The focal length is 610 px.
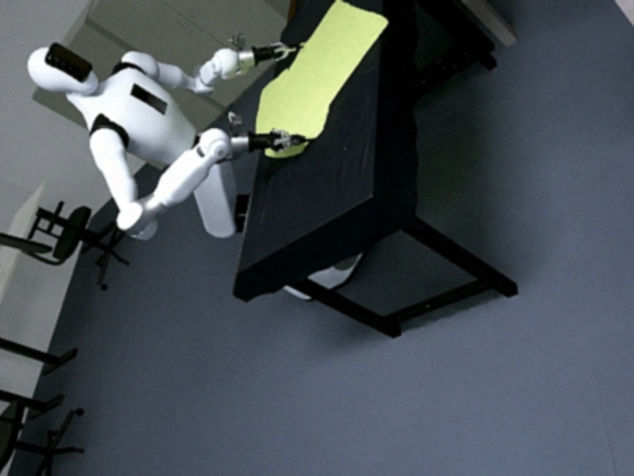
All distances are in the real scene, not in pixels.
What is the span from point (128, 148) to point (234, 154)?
519mm

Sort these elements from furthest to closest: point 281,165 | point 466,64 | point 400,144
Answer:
point 466,64
point 281,165
point 400,144

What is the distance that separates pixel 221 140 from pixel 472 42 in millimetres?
1216

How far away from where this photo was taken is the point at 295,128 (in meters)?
2.109

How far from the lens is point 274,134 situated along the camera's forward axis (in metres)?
1.967

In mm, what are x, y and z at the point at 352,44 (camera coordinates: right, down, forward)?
(117, -648, 2059)

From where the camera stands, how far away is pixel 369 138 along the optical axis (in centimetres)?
173.4

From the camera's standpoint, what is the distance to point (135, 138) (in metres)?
2.178

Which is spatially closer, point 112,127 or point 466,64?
point 112,127

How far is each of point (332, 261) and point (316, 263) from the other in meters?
0.055

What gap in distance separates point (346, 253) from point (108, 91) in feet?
3.531

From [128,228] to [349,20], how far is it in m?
1.041

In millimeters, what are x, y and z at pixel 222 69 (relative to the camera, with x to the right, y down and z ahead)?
(-351, -626, 2275)

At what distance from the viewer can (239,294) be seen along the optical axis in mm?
2086

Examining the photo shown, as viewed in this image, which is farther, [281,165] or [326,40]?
[326,40]

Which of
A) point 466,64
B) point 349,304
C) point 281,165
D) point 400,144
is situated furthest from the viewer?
point 466,64

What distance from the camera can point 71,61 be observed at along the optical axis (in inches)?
81.73

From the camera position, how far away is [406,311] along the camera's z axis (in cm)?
221.5

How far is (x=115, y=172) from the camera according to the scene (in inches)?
79.72

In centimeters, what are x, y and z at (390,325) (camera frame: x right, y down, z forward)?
(27.3, 32.7, 229.3)

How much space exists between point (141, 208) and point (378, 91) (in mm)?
807

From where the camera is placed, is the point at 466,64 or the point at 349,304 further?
the point at 466,64

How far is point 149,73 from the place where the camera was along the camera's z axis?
2.357m
